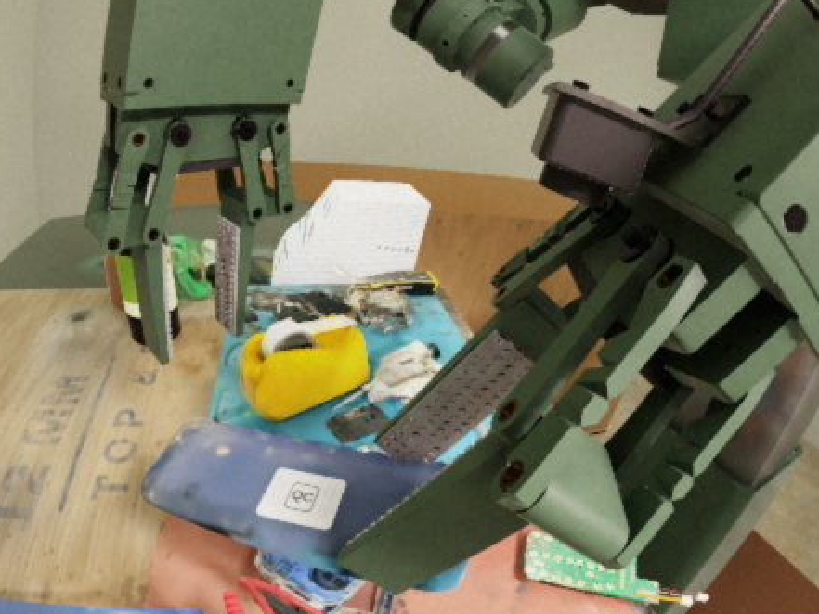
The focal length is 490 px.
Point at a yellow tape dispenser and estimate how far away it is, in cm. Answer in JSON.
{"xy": [303, 371], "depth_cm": 35.7}
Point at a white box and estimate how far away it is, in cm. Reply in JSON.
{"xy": [353, 240], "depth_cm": 58.0}
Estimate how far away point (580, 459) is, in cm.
9.5
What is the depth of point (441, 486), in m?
0.113
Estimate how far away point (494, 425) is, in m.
0.101
